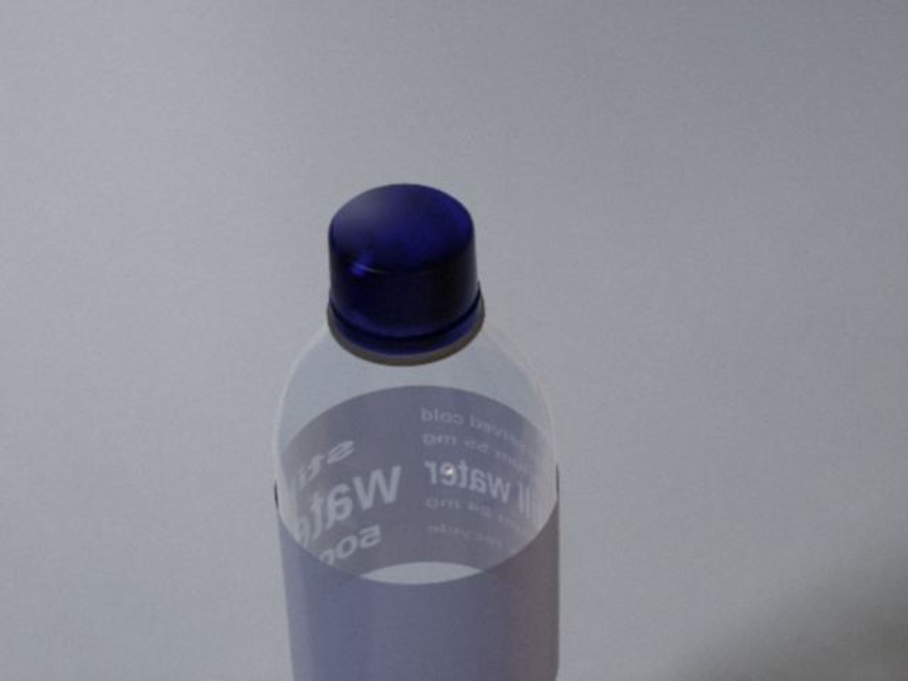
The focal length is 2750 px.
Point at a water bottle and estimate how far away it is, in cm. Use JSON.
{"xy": [443, 515], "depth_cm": 56.6}
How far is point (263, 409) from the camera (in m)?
0.842
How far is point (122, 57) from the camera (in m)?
0.983
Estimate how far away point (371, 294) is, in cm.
54.6
